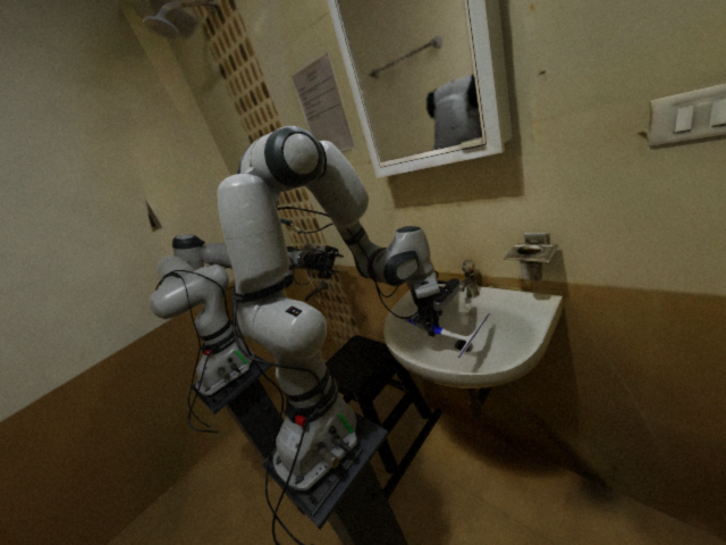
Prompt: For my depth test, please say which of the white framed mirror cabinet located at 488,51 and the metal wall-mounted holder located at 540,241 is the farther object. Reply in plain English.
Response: The metal wall-mounted holder, I'd say.

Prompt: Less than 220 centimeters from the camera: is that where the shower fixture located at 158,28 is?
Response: yes

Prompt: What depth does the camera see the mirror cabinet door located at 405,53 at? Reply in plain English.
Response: Roughly 73.3 centimeters from the viewpoint.

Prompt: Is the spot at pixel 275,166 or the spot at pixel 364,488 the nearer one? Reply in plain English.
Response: The spot at pixel 275,166 is closer.

